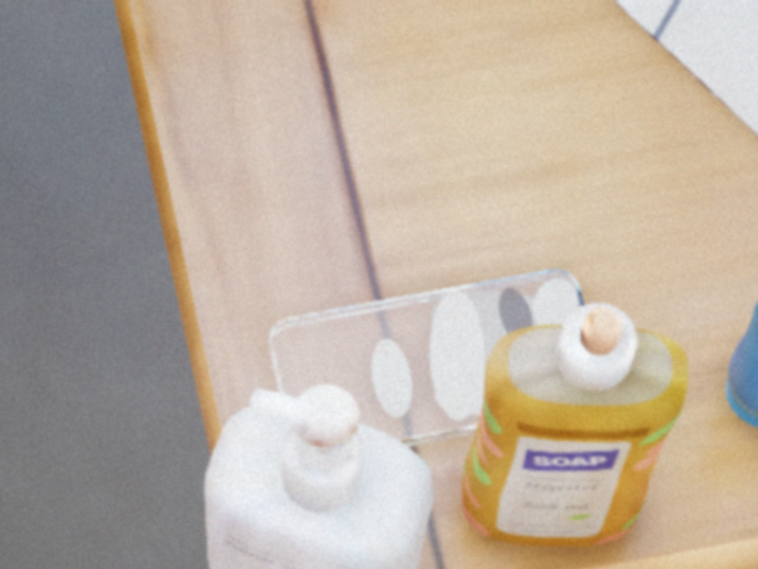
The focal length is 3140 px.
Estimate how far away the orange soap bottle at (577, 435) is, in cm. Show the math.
True size ≈ 7.9 cm
Edge pixels: (479, 415), (659, 453)
Apparent size = sqrt((659 - 479)^2 + (453 - 415)^2) = 184 px
Distance from the camera = focal length * true size / apparent size = 3140 * 7.9 / 184 = 134.8 cm
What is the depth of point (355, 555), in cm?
128.8
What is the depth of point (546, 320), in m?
1.455
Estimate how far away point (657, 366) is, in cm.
127.2
